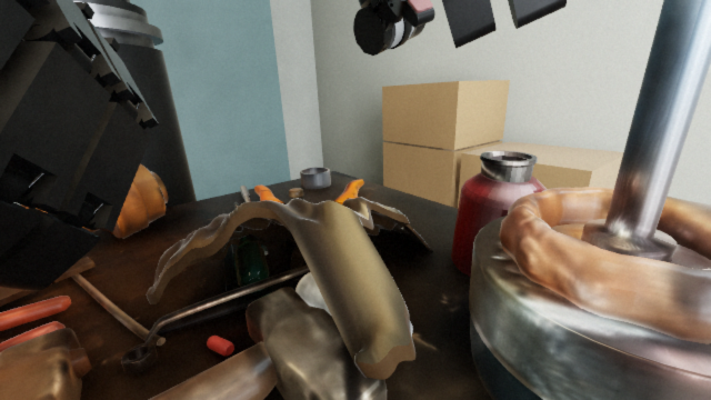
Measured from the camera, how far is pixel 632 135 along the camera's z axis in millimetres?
108

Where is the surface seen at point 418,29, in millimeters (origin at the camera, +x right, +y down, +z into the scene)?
(151, -411, 727)

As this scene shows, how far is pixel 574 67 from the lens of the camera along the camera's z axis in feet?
4.394

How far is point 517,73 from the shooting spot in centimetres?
153.6

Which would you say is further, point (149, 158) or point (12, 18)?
point (149, 158)

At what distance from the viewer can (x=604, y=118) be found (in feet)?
4.255

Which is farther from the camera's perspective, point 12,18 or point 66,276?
point 66,276

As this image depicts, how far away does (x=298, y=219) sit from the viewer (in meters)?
0.173

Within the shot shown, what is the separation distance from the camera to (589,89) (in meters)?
1.317

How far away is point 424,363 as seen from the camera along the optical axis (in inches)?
6.44

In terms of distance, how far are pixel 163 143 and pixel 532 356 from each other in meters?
0.513

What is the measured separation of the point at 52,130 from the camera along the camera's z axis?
11.2 centimetres

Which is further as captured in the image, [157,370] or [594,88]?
[594,88]

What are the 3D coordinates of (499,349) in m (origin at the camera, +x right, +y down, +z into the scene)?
(0.057, 0.059, 0.120)

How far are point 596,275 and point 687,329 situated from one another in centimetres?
2.3

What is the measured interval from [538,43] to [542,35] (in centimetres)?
3.8

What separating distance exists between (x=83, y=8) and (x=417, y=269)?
0.898 ft
